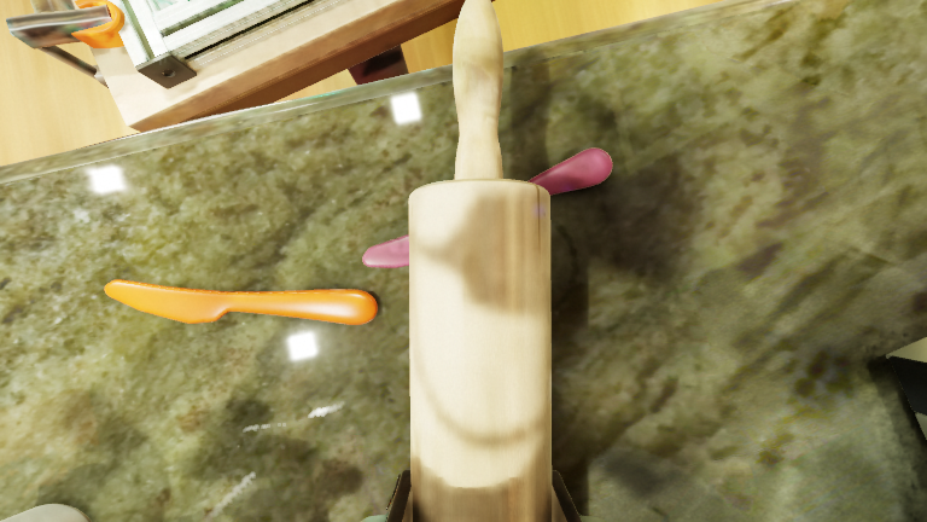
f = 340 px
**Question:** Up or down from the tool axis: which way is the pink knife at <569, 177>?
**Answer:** Move up.

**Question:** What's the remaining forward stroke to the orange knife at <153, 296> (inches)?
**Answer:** Around 1.9 in forward.

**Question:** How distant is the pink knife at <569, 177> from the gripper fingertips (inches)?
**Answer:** 7.0 in.

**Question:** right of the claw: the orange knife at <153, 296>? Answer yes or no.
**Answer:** No

